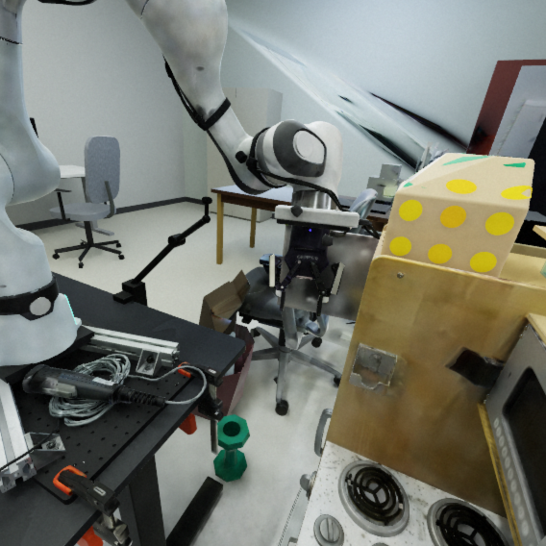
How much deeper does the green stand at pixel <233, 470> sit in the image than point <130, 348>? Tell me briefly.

482 millimeters, approximately.

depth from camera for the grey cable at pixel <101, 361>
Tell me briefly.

605 millimeters or so.

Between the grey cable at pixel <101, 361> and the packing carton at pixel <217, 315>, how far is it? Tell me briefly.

It's about 584 millimeters.

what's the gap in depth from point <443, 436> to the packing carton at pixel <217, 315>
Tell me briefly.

The gap is 611 millimeters.

